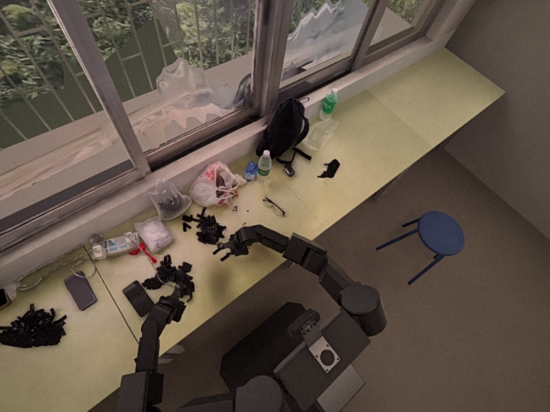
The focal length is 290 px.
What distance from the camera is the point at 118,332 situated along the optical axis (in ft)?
3.92

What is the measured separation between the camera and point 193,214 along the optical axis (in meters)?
1.47

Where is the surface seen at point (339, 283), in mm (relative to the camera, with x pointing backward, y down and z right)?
(-1004, 267, 220)

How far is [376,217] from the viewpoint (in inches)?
96.88

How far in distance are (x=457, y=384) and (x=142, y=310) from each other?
205.8 centimetres

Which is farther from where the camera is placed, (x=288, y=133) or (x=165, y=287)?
(x=288, y=133)

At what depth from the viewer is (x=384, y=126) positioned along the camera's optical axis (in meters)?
1.92

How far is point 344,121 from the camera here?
1.90 m

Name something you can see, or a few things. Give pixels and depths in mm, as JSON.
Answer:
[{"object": "clear plastic bag", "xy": [318, 141], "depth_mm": 1756}, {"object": "black backpack", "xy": [291, 120], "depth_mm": 1493}, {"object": "white packet", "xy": [158, 232], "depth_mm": 1359}, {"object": "white plastic bag", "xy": [218, 184], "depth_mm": 1499}]

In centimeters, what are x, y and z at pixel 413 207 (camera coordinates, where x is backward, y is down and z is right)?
(-255.9, 0.9, 121.2)

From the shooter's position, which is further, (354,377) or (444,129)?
(444,129)

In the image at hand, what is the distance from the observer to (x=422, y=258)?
92.24 inches

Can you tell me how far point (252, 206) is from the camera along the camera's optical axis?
60.35 inches

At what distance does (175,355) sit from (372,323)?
56.72 inches

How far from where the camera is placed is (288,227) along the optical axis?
4.939 ft

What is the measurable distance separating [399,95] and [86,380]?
237.3 centimetres

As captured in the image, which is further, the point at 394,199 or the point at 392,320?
the point at 394,199

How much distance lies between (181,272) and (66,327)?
482 mm
